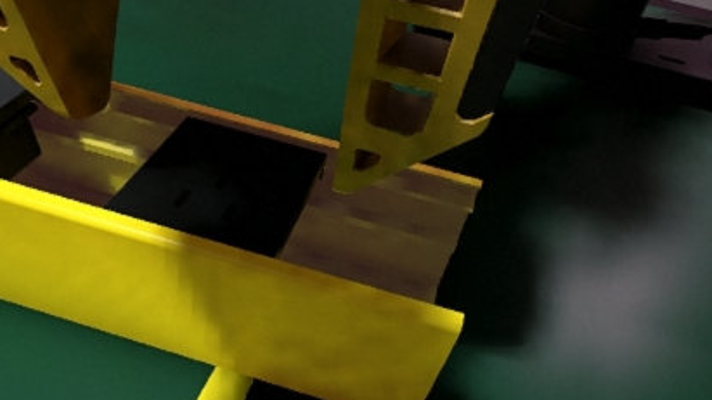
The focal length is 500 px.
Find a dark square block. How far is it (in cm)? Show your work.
Position in the image: (252, 179)
Edges: (145, 161), (304, 207)
Span in the image = sqrt((304 - 145)^2 + (207 - 161)^2) = 166 px
True span: about 4.4 cm
Distance = focal length * true span / span in the image = 500 * 4.4 / 166 = 13.3 cm
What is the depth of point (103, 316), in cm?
14.3
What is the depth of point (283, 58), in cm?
27.5
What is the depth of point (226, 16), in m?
0.30
